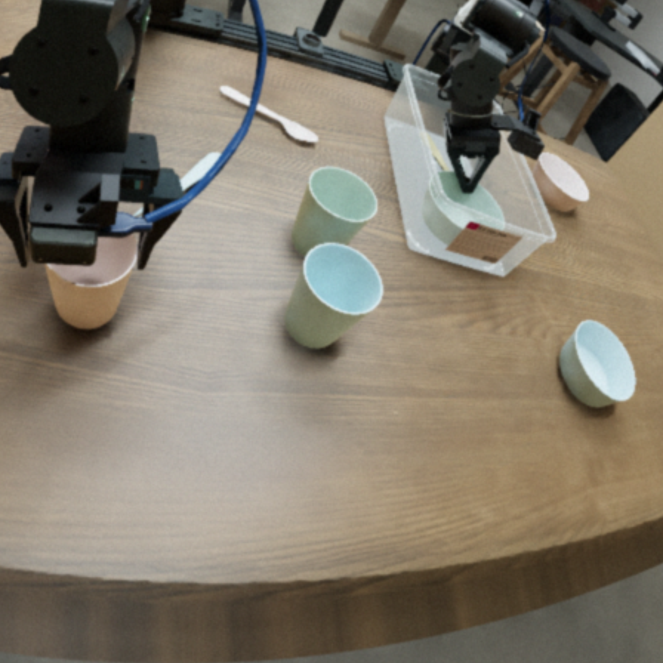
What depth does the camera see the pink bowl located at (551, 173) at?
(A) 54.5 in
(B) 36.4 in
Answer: B
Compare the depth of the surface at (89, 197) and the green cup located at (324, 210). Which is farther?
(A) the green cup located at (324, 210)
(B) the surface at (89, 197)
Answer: A
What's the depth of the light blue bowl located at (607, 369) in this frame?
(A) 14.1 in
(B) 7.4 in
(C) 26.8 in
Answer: C
